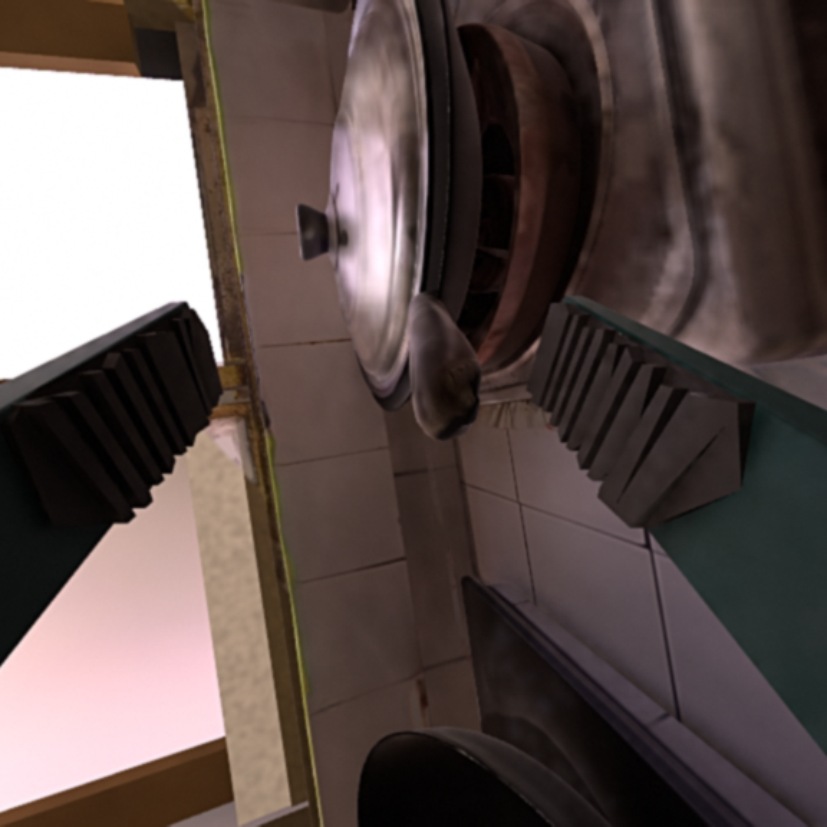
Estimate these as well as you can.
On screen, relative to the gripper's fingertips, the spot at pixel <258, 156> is higher.
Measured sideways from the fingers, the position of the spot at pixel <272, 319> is 133 mm left.
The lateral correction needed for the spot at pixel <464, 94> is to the right.
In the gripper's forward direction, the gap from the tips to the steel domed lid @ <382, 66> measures 175 mm.
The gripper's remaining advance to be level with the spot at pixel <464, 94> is 129 mm.
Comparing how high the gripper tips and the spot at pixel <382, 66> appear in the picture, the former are lower.
